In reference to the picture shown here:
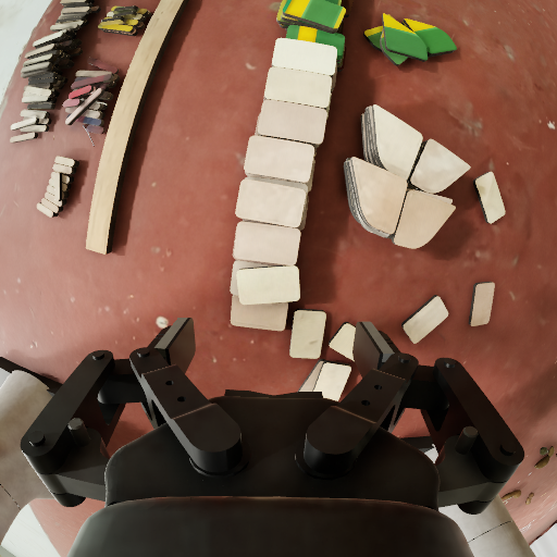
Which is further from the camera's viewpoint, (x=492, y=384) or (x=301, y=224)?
(x=492, y=384)

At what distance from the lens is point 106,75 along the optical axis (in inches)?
7.05

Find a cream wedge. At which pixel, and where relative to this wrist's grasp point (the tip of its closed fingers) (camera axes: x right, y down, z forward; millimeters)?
(388, 148), offset (81, -122, 28)

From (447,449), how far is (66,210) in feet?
1.074

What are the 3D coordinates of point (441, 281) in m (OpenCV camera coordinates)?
(0.158, 0.003, 0.248)

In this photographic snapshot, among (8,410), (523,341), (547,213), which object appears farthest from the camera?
(523,341)

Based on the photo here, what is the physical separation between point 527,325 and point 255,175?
367 mm

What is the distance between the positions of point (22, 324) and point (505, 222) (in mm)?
576

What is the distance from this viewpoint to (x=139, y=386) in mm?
96

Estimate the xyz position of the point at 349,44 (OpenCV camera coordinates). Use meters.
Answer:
(0.064, -0.211, 0.191)

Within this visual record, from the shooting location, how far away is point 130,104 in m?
0.193

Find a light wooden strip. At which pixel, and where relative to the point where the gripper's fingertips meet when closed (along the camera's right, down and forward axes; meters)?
[121, 127], offset (-0.134, -0.159, 0.046)

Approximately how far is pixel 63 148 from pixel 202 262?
0.192 m

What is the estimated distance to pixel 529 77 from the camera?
0.612 feet

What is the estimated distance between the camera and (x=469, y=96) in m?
0.201

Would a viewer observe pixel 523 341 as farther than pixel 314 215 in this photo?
Yes

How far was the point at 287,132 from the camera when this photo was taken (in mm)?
186

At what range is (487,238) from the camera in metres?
0.238

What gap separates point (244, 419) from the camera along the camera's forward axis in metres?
0.072
